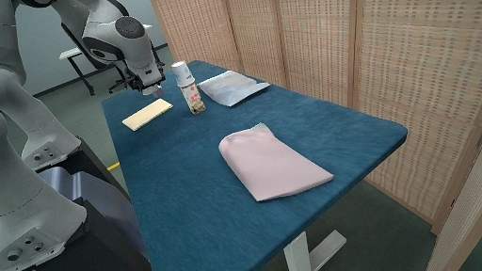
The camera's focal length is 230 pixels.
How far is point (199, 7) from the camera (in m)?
1.608
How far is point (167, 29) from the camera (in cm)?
160.8
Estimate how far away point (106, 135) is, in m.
2.739
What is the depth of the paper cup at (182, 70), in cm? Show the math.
Physical span ≈ 9.8 cm
Opposite edges: (179, 61), (187, 85)
Span in the image = √((187 − 179)² + (85 − 61)²) = 25 px
Distance from the camera = focal length × physical span ÷ span in the image = 230 × 9.8 ÷ 25 = 90.2 cm
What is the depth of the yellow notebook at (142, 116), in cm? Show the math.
Physical span ≈ 21.0 cm
Opposite edges: (128, 126), (167, 102)
Span in the image = √((167 − 128)² + (126 − 102)²) = 46 px
Distance from the camera = focal length × physical span ÷ span in the image = 230 × 21.0 ÷ 46 = 105.0 cm
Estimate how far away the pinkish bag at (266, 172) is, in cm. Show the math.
Physical span ≈ 16.3 cm
Opposite edges: (251, 193), (287, 145)
Span in the image = √((287 − 251)² + (193 − 145)²) = 60 px
Distance from the camera = focal length × physical span ÷ span in the image = 230 × 16.3 ÷ 60 = 62.5 cm
